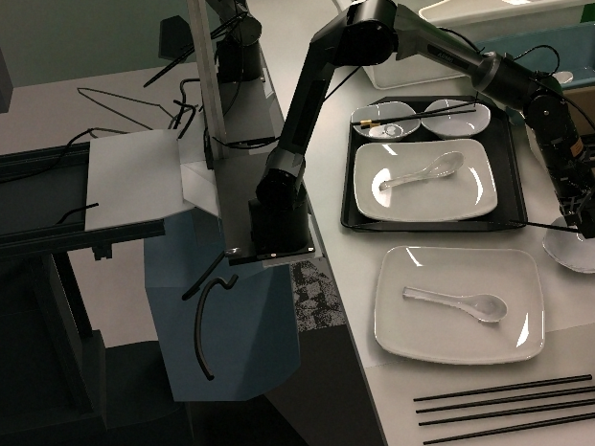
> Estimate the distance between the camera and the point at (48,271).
172 cm
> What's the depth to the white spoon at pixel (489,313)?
119 cm
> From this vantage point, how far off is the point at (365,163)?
150 cm
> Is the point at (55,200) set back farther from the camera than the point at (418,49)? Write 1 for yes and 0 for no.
1
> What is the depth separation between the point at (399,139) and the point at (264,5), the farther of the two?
59 cm
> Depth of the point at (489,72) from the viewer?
110 cm
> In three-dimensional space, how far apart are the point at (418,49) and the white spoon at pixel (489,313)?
39 cm
